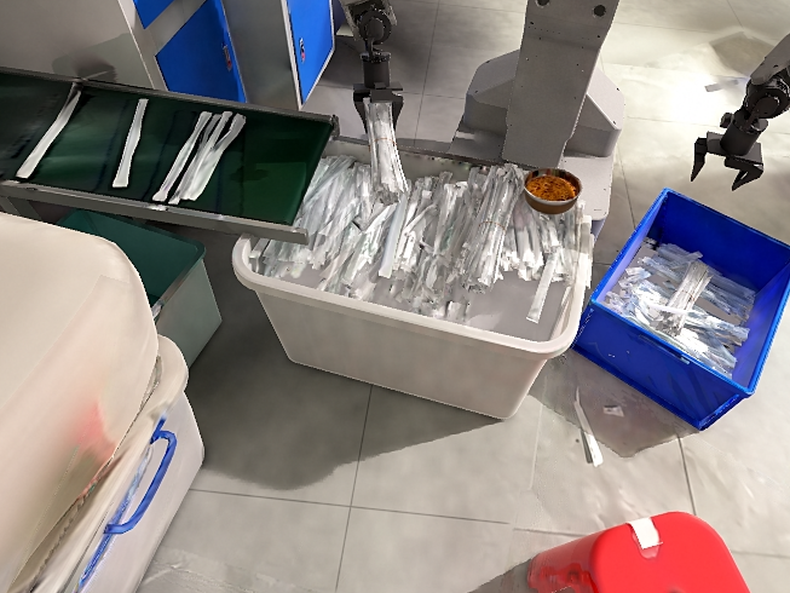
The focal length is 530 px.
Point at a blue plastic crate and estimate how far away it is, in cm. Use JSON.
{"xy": [702, 391], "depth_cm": 128.3}
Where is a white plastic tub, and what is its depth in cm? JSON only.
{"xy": [422, 362], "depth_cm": 116.9}
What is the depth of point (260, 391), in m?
1.348
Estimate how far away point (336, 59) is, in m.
2.323
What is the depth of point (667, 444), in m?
1.332
